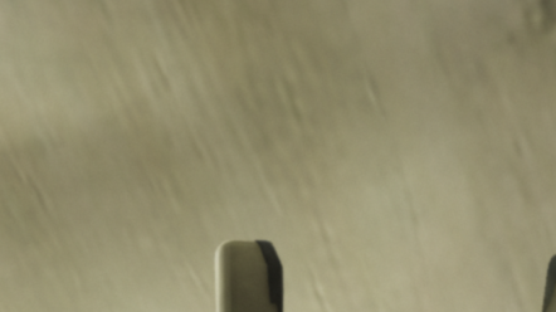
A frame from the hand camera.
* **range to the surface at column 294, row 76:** 26.5 centimetres
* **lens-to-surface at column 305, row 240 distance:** 28.4 centimetres
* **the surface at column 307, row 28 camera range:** 25.9 centimetres
